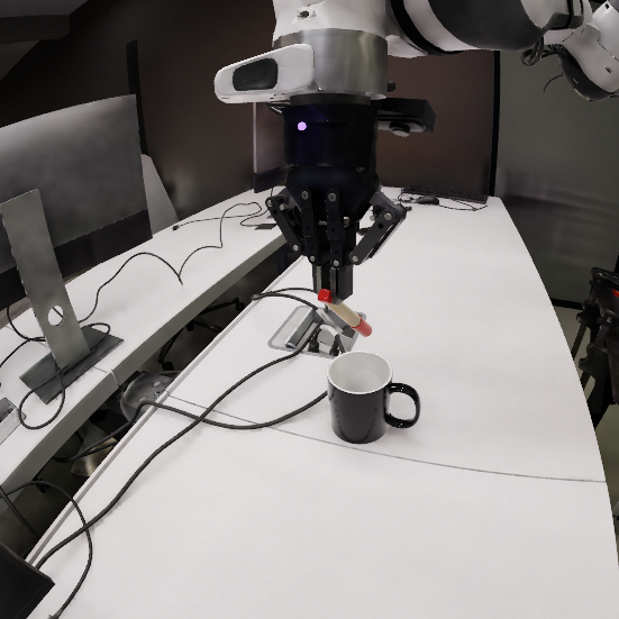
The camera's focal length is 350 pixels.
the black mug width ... 11.0 cm
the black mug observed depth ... 41.2 cm
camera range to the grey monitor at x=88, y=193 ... 55.2 cm
